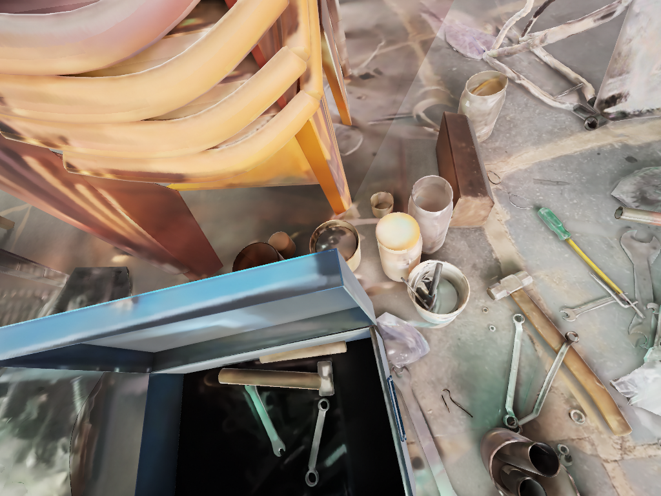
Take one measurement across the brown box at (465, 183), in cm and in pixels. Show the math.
Physical size ≈ 29.6 cm
Endpoints: (452, 112), (474, 225)
Size in the image = sqrt((474 - 452)^2 + (225 - 112)^2) = 115 px
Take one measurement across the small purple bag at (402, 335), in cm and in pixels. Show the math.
Physical size ≈ 7.9 cm
Endpoints: (384, 344), (415, 329)
Size in the image = sqrt((415 - 384)^2 + (344 - 329)^2) = 34 px
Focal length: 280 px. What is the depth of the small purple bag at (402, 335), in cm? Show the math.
Distance = focal length * physical size / size in the image = 280 * 7.9 / 34 = 65.1 cm
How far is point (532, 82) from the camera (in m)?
0.822
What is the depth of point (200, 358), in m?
0.548
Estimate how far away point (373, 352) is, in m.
0.564
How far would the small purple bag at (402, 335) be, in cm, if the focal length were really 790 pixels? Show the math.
Distance = focal length * physical size / size in the image = 790 * 7.9 / 34 = 183.6 cm
